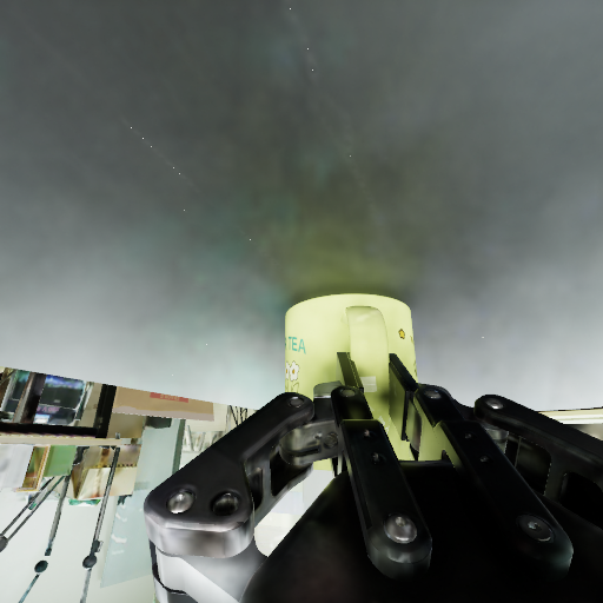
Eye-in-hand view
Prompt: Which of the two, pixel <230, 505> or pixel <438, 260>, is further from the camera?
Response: pixel <438, 260>

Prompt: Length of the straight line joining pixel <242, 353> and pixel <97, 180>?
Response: approx. 238 millimeters

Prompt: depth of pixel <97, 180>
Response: approx. 125 millimeters

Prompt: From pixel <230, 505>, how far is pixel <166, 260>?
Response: approx. 131 millimeters

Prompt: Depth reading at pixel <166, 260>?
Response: approx. 177 millimeters

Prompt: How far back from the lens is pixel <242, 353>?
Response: approx. 342 millimeters

